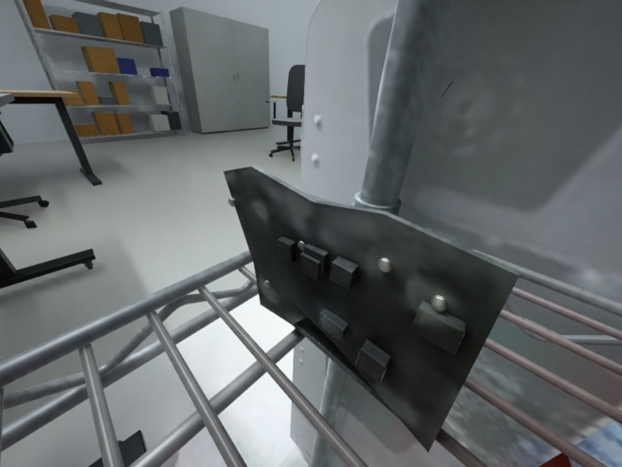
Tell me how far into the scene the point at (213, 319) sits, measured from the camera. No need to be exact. 0.11 m
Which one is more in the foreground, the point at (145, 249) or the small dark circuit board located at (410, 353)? the small dark circuit board located at (410, 353)
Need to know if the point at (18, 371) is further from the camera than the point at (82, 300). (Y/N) N
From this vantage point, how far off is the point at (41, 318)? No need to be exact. 0.86 m
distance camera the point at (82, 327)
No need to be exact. 0.07 m
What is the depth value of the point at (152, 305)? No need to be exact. 0.08 m
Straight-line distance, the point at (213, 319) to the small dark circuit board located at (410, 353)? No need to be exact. 0.09 m
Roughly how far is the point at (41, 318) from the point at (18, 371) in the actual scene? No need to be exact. 1.31 m
